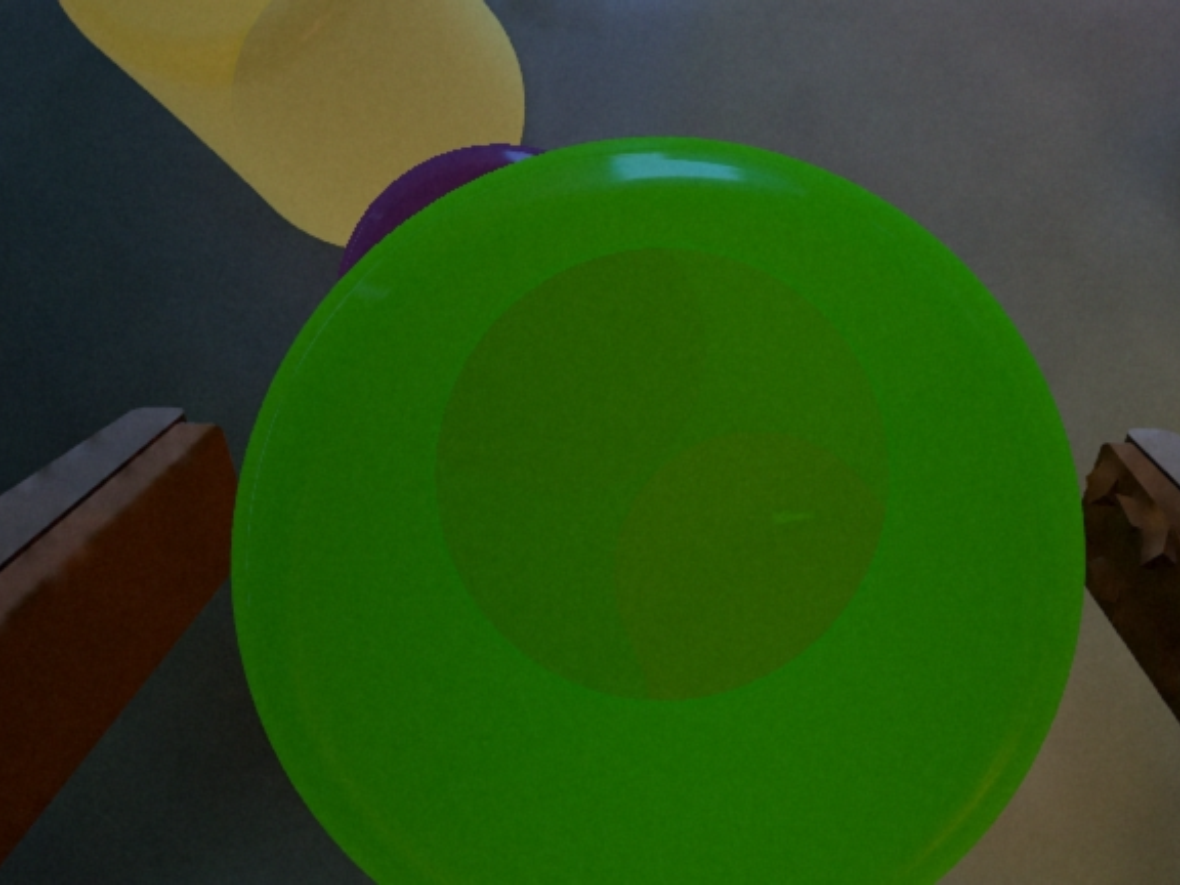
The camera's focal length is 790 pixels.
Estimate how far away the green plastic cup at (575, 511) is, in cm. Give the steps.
Actual size ≈ 5.2 cm
Edge pixels: (233, 511), (1081, 511)
Size in pixels = 1081 − 233 = 848 px
Distance from the camera = focal length × actual size ÷ size in pixels = 790 × 5.2 ÷ 848 = 4.8 cm
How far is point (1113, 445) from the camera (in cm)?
6.5
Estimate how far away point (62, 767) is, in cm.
4.8
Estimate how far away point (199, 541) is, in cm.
6.2
